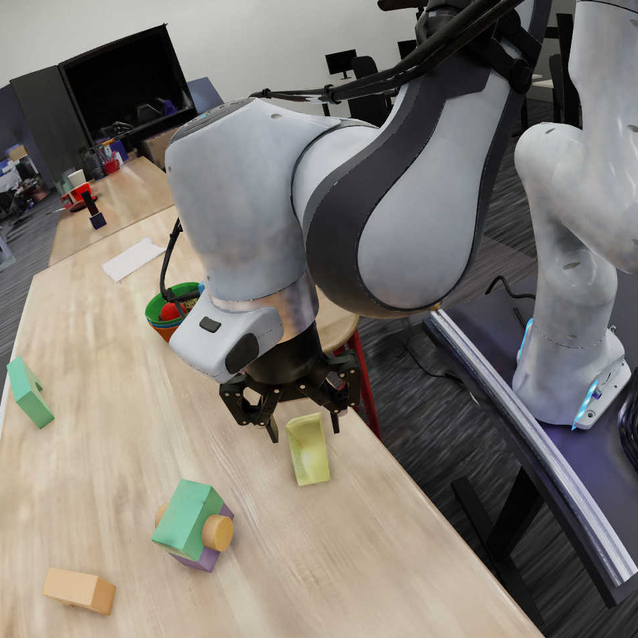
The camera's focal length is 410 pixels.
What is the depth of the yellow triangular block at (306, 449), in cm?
46.7
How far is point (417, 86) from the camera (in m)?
0.159
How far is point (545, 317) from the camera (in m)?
0.430
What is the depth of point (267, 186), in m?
0.254
